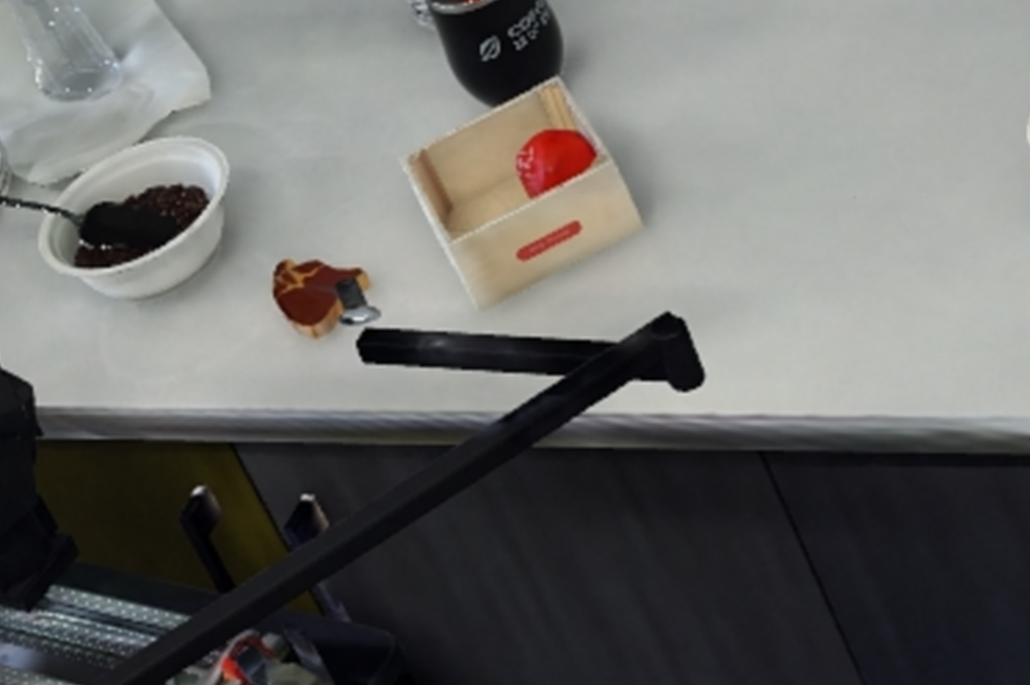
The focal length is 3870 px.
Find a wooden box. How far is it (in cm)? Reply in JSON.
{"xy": [481, 178], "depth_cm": 284.9}
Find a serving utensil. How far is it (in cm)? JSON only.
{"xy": [120, 227], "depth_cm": 295.1}
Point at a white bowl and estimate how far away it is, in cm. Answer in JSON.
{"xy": [89, 191], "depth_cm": 297.7}
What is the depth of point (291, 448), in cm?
279.2
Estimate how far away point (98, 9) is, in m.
3.270
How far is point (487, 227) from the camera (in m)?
2.715
